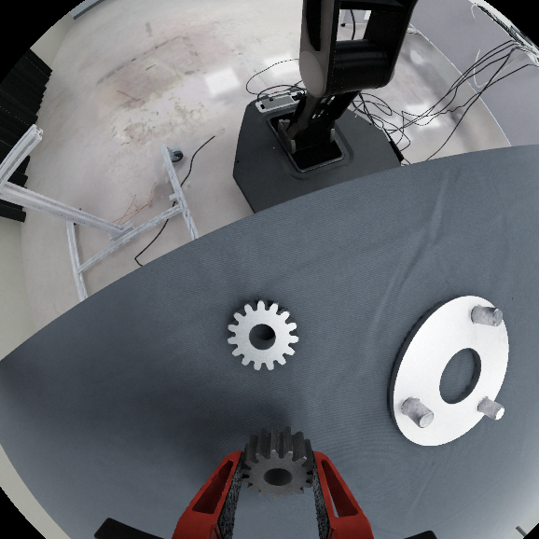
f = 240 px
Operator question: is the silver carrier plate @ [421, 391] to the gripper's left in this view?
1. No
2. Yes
1
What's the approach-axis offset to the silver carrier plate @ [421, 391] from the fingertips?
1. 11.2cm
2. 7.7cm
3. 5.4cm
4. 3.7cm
4
